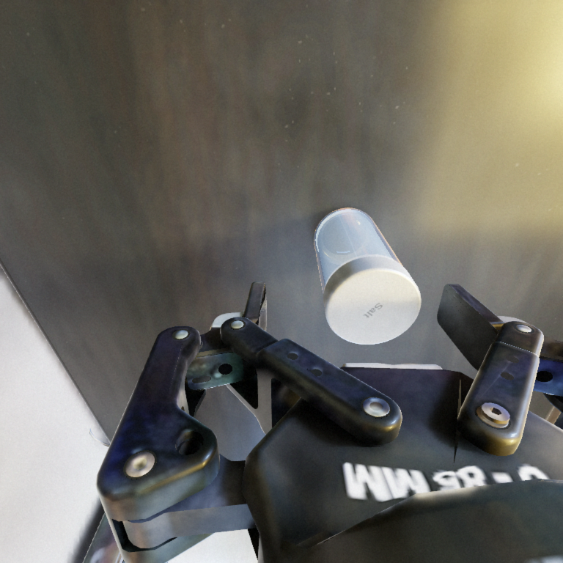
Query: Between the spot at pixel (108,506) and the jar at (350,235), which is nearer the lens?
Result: spot at pixel (108,506)
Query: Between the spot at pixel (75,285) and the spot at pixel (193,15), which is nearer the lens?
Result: spot at pixel (193,15)
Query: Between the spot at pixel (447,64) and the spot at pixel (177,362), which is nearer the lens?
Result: spot at pixel (177,362)
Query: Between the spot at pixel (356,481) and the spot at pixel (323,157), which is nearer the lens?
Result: spot at pixel (356,481)
